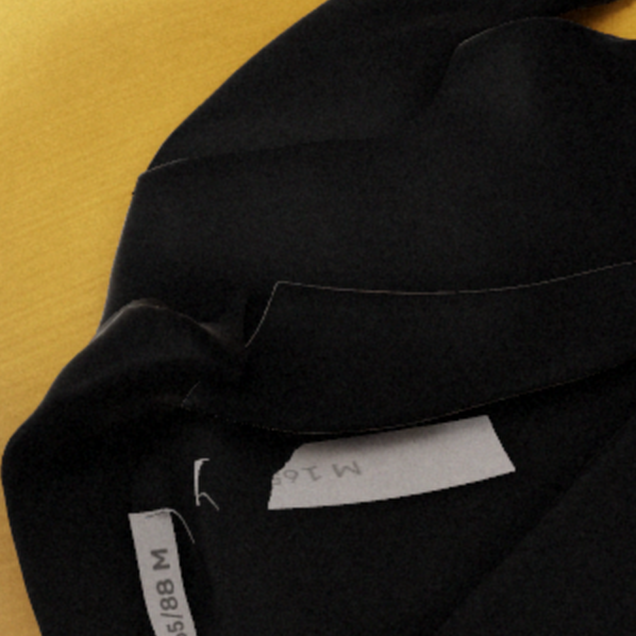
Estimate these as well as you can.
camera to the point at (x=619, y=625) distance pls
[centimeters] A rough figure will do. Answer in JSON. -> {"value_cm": 16}
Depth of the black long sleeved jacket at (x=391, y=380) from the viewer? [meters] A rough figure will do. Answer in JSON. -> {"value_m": 0.20}
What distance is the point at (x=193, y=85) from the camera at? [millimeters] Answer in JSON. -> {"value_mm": 314}
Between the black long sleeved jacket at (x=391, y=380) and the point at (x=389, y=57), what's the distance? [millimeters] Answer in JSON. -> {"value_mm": 172}
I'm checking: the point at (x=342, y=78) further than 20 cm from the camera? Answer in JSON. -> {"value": true}
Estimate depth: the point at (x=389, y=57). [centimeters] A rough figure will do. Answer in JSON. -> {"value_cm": 28}
